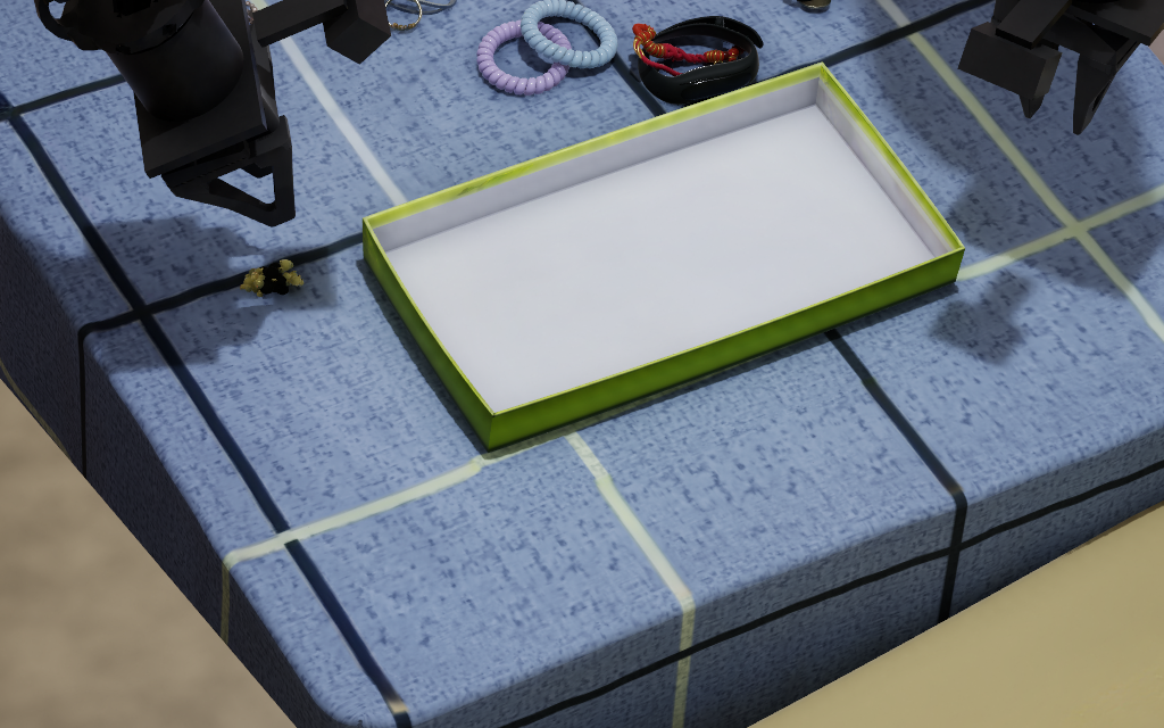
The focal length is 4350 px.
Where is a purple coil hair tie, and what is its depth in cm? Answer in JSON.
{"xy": [505, 33], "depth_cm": 243.8}
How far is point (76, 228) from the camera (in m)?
2.33
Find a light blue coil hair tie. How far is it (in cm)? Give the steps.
Pixel: (554, 8)
Opposite edges: (521, 18), (617, 50)
Span in pixels = √((617 − 521)² + (50 − 18)²) = 101 px
Actual span ≈ 5.6 cm
Depth = focal length × actual span ÷ span in pixels = 4350 × 5.6 ÷ 101 = 241.2 cm
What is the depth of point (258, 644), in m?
2.18
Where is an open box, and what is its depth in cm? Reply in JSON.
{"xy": [737, 259], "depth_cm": 233.7}
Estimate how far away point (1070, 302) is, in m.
2.33
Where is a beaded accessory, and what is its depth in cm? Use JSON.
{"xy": [260, 286], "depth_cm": 230.0}
